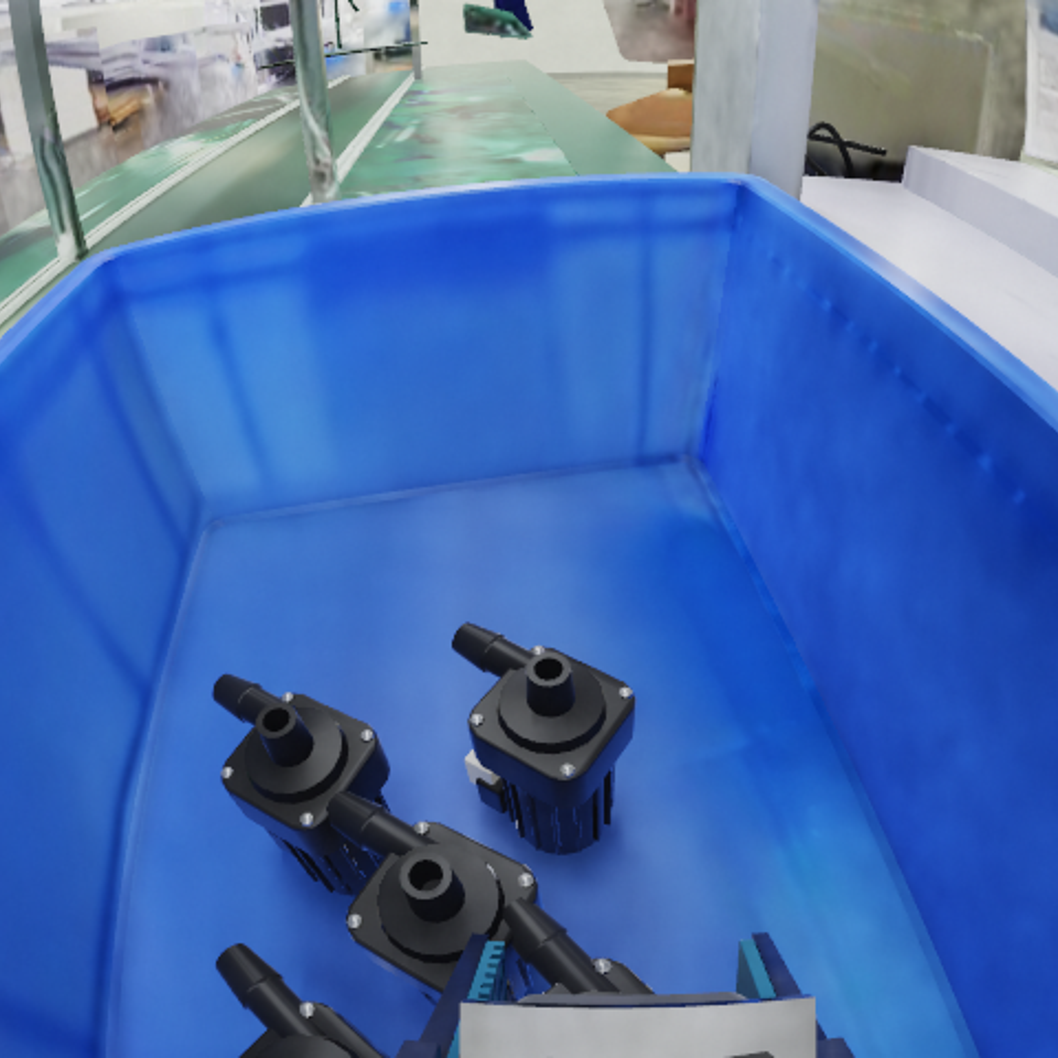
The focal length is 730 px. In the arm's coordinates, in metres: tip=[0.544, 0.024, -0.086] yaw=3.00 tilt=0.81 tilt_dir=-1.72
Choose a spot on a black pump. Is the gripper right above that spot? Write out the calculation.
Black pump: pixel (549, 748)
Where the gripper would land: (619, 981)
Offset right in the image ≈ -0.018 m
Offset up in the image ≈ 0.064 m
Image right, in the arm's axes = (cos(yaw), sin(yaw)) = (cos(3.00), sin(3.00)) = (-0.990, 0.141)
Image up, in the arm's axes = (-sin(yaw), cos(yaw)) = (-0.141, -0.990)
Move = offset right × image right + offset up × image up = -0.018 × (-0.990, 0.141) + 0.064 × (-0.141, -0.990) = (0.009, -0.066) m
Target = tip + move = (0.544, 0.024) + (0.009, -0.066) = (0.553, -0.042) m
Distance to move = √(0.009² + (-0.066)²) = 0.067 m
Lined up (within 0.02 m)? 0.067 ≥ 0.02, so no
